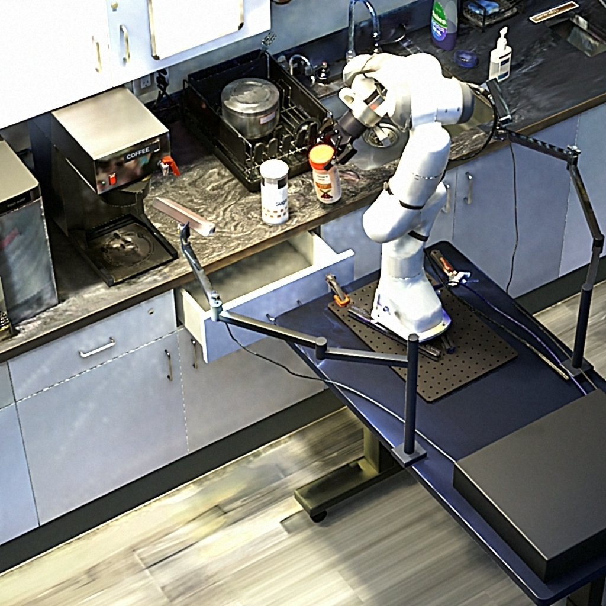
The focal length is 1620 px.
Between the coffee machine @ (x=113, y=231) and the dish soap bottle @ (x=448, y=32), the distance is 4 ft.
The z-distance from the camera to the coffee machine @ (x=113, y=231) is 15 ft.
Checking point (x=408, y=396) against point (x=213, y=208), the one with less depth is point (x=408, y=396).
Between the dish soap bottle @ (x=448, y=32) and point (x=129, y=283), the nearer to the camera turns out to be point (x=129, y=283).
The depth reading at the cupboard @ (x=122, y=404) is 15 ft.
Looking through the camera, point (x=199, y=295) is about 15 ft away.
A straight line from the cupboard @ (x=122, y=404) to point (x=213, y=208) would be 2 ft long.
